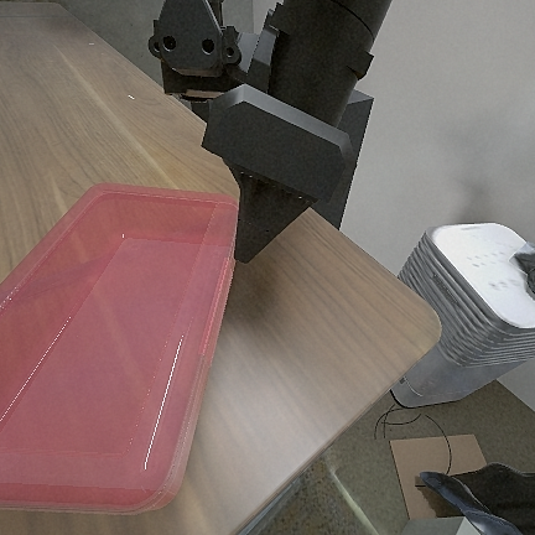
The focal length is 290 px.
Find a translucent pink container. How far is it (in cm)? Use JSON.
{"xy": [45, 379], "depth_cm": 13.1}
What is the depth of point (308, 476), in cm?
88.1
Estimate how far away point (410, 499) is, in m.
0.856
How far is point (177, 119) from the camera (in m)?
0.453
